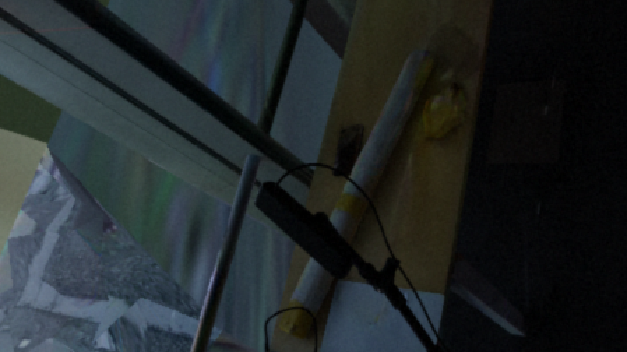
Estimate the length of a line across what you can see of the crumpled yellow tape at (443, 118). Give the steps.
Real size ≈ 14.4 cm
Opposite edges: (424, 131), (463, 92)
Apparent size = sqrt((463 - 424)^2 + (131 - 92)^2) = 55 px
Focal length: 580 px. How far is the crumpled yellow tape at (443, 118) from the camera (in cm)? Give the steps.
Distance from the camera = focal length * real size / apparent size = 580 * 14.4 / 55 = 151.9 cm
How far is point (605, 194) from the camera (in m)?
1.918
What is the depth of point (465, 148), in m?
1.460
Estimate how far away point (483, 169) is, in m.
2.192
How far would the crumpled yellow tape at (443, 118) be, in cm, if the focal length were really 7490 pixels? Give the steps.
Distance from the camera = focal length * real size / apparent size = 7490 * 14.4 / 55 = 1961.0 cm
